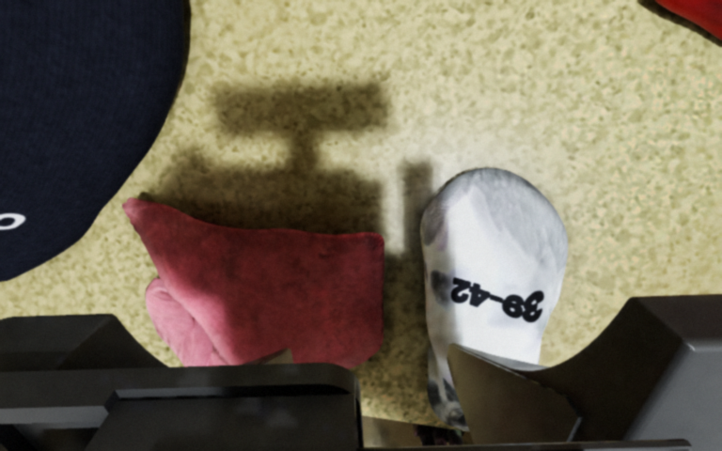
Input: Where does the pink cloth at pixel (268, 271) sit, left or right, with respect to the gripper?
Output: Left.
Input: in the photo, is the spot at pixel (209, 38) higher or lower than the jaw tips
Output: Higher.
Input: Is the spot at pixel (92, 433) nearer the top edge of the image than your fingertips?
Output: No.
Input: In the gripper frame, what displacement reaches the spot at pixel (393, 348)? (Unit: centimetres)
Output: 1.8 centimetres to the right, then 5.0 centimetres down, then 4.5 centimetres forward.
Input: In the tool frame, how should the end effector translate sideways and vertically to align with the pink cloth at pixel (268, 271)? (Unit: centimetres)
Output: 5.5 centimetres to the left, then 1.9 centimetres up.
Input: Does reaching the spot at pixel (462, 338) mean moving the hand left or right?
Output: Right.
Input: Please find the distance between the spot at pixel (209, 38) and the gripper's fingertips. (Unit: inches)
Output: 7.9 inches.
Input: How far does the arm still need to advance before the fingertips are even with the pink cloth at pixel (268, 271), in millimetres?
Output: 40 millimetres.
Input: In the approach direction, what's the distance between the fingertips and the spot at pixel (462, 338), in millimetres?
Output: 20 millimetres.
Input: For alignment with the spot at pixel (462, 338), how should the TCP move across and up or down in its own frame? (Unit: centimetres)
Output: 5.2 centimetres to the right, then 1.3 centimetres down.
